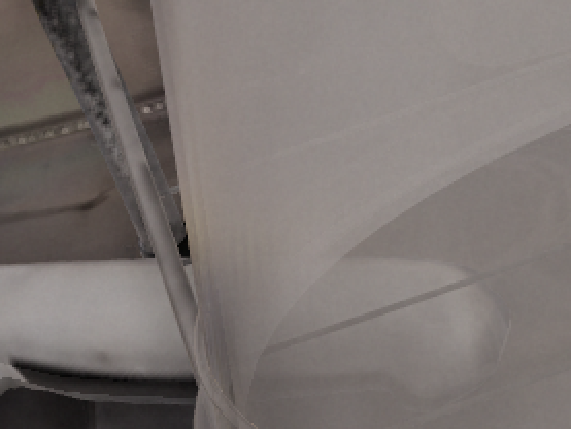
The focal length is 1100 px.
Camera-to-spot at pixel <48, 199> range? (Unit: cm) Roughly 35.6 cm from the viewpoint.
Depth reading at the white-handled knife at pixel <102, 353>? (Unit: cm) Approximately 26.9 cm.
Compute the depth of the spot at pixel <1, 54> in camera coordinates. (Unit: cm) Estimated at 35.7 cm.
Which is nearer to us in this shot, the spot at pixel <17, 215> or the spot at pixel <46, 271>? Looks like the spot at pixel <46, 271>.
